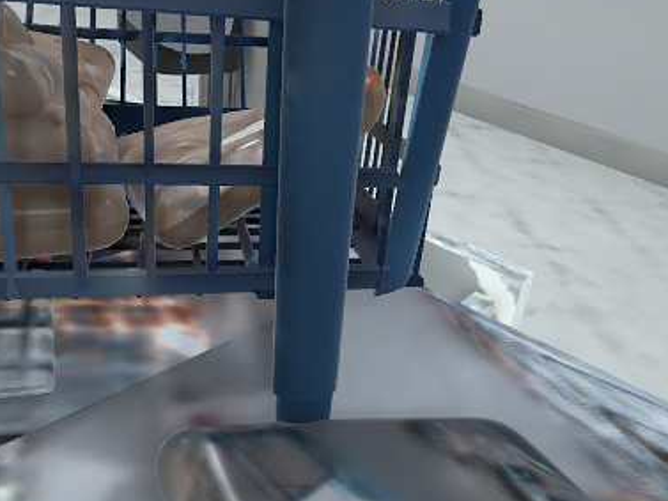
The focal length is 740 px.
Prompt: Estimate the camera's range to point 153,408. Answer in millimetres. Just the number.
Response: 282

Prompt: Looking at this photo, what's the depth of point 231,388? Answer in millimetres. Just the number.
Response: 295

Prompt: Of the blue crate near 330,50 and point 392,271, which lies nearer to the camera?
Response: blue crate near 330,50

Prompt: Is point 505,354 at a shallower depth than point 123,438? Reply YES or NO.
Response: NO

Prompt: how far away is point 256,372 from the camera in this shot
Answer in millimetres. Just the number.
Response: 305

